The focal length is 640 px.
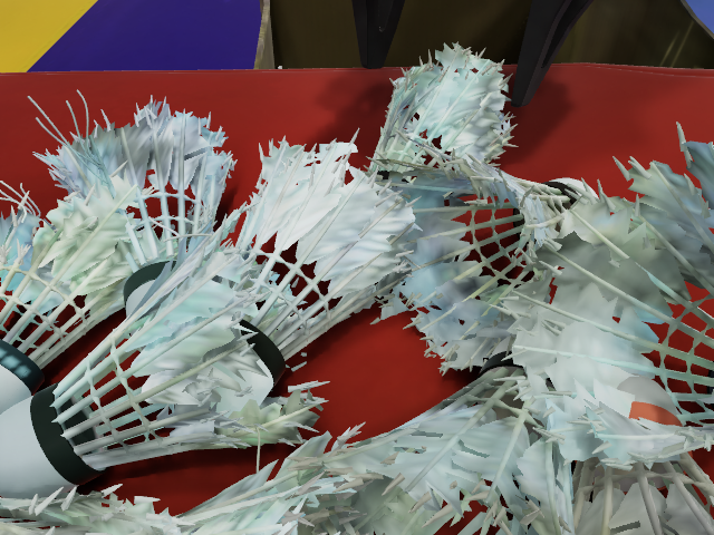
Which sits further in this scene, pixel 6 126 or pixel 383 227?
pixel 6 126

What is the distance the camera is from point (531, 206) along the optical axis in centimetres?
16.8

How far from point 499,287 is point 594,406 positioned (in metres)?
0.078

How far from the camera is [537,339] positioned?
0.157 m

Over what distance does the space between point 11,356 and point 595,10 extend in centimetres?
67.5

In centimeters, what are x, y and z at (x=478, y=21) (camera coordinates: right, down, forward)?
(13.6, -27.6, 71.4)

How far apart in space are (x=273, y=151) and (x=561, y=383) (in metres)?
0.112

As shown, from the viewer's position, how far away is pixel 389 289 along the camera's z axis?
0.693ft

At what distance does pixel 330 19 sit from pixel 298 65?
0.066 meters

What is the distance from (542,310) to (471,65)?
0.120 meters

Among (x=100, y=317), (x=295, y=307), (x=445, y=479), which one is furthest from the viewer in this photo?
(x=100, y=317)

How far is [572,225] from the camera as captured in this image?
0.157 meters

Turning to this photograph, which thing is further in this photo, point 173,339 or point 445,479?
point 173,339

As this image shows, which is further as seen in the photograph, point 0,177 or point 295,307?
point 0,177

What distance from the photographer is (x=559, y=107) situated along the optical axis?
0.995 feet

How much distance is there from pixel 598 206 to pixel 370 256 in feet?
0.208

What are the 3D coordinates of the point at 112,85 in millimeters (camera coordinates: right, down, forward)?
(-127, -94, 329)

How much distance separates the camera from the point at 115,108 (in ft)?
1.021

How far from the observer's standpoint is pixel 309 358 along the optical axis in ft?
0.642

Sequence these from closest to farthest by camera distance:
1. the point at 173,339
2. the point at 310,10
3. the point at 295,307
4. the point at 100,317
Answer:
the point at 173,339
the point at 295,307
the point at 100,317
the point at 310,10

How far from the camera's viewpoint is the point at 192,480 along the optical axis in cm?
16.7

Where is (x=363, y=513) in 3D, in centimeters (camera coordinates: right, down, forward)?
(0.1, 5.8, 14.9)

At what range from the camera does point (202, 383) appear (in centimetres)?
14.5
